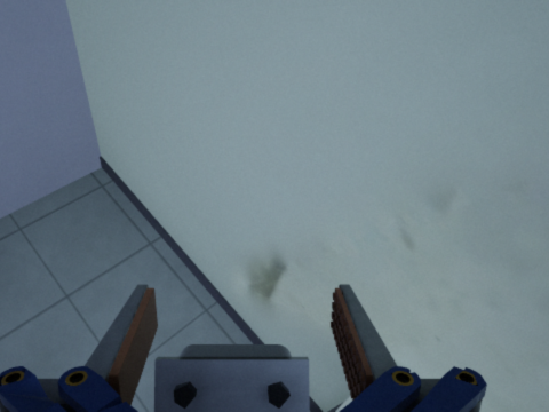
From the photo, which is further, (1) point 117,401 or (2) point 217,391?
(1) point 117,401

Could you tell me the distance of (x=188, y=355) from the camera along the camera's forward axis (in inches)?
3.24

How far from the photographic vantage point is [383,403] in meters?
0.116

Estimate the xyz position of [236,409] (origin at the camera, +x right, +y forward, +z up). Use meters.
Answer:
(-0.007, 0.074, -0.035)

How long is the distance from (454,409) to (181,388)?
0.080 m

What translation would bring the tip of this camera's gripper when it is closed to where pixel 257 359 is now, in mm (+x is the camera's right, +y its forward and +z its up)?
(11, -123, 13)

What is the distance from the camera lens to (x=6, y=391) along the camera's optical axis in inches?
4.51

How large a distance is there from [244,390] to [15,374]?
8.7 cm

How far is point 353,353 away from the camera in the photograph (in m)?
0.147

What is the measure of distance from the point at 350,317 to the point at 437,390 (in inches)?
1.80

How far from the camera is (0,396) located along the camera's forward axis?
0.114 metres

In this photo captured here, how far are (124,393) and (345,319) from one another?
82 millimetres

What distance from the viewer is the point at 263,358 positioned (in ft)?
0.247

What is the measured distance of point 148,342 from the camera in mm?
168

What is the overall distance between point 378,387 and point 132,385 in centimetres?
8.3

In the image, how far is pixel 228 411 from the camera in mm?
74

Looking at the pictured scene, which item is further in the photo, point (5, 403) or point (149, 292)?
point (149, 292)

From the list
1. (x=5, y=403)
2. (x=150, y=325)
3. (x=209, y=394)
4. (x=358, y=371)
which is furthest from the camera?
(x=150, y=325)

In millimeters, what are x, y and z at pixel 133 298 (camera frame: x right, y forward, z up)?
(-57, 169, -37)

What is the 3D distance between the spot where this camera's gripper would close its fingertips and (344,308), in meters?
0.051

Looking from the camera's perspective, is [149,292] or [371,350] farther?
[149,292]

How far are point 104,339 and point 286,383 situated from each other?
0.308 ft

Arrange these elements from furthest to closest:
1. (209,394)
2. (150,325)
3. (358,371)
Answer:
(150,325)
(358,371)
(209,394)

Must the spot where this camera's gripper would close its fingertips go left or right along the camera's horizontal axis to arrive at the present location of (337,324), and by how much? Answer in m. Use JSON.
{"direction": "right", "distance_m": 0.039}

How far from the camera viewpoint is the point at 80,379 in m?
0.122

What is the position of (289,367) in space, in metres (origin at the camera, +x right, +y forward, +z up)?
(0.003, 0.075, -0.028)
